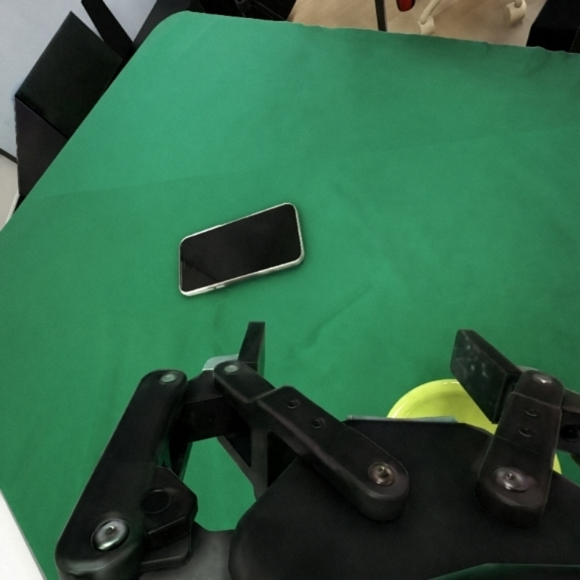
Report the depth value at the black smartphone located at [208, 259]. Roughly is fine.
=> 39cm
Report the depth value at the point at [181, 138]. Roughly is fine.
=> 49cm
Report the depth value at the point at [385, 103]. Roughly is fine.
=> 38cm
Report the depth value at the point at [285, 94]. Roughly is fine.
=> 44cm
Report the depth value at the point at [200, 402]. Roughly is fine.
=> 10cm
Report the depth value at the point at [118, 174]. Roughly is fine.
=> 51cm
